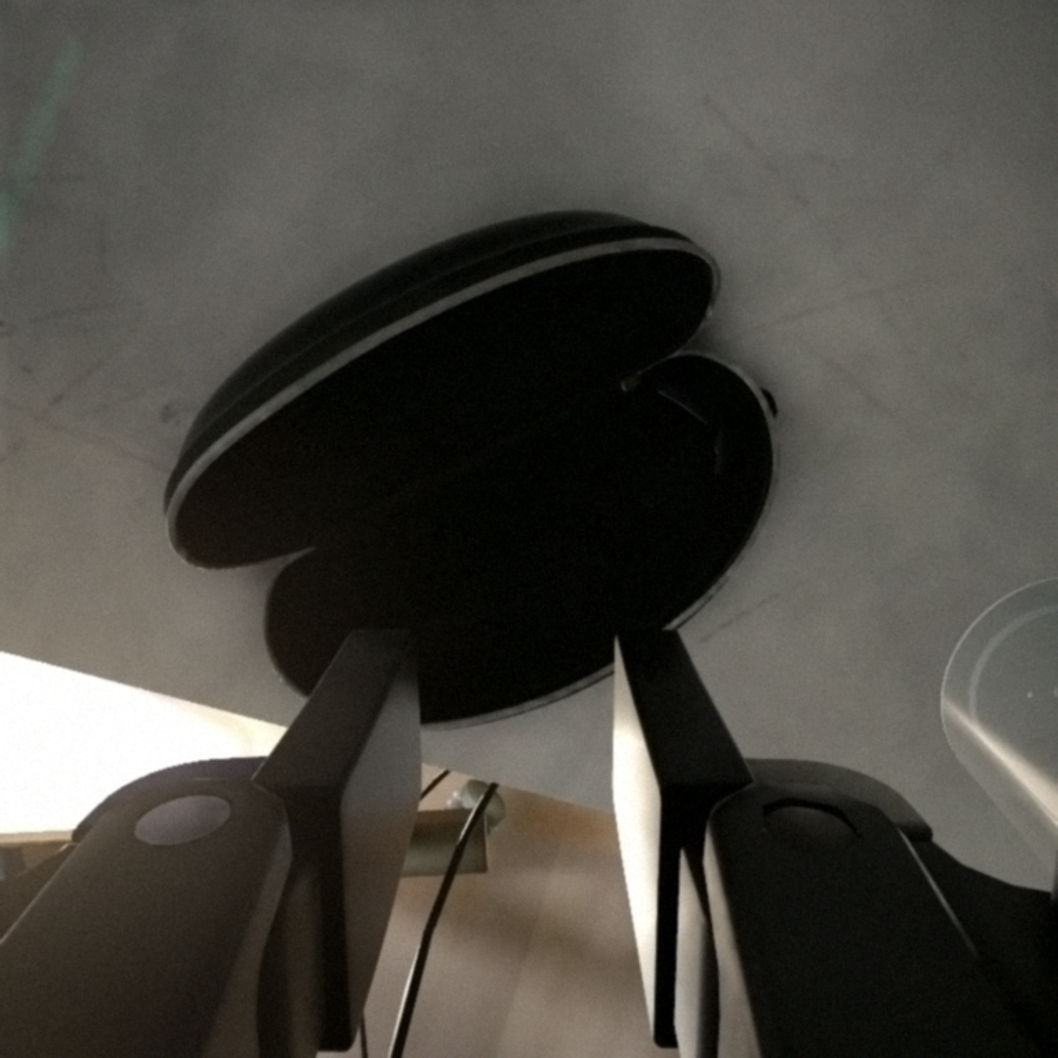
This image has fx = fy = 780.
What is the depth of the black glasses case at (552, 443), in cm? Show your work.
Physical span ~ 15.3 cm
Opposite edges: (267, 586), (724, 358)
Apparent span = sqrt((724 - 267)**2 + (586 - 358)**2) = 511 px
Depth = focal length * physical span / apparent span = 780 * 15.3 / 511 = 23.4 cm
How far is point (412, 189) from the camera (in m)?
0.233
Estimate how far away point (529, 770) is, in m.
0.274
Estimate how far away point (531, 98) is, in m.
0.229
